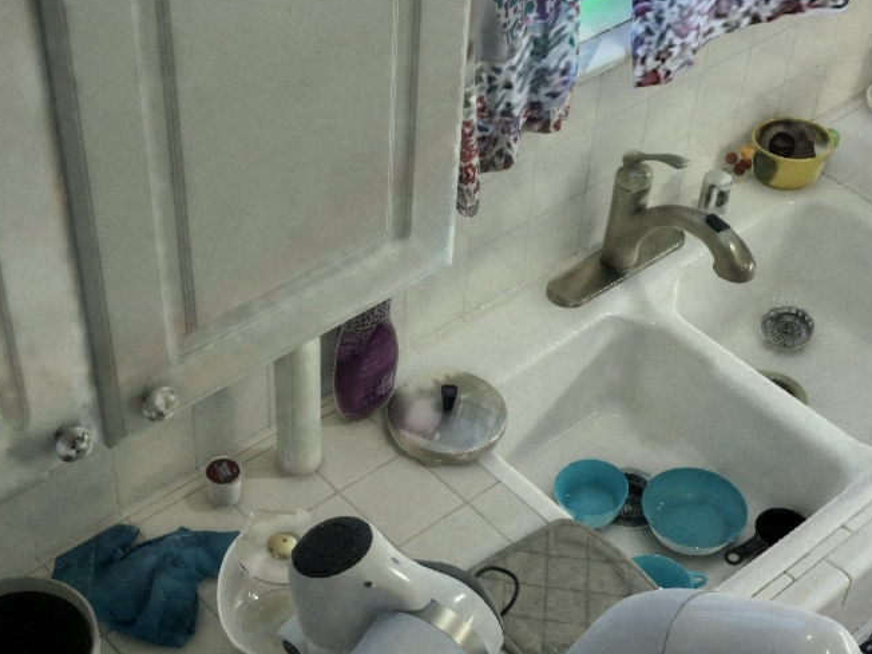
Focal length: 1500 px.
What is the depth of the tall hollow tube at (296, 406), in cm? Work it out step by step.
Real span ≈ 5.4 cm
Opposite edges: (275, 406), (320, 406)
Apparent span = 320 - 275 = 45 px
Distance = focal length * real span / apparent span = 1500 * 5.4 / 45 = 180.0 cm
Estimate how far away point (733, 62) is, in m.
2.19
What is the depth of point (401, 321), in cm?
198.2
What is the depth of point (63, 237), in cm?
107.4
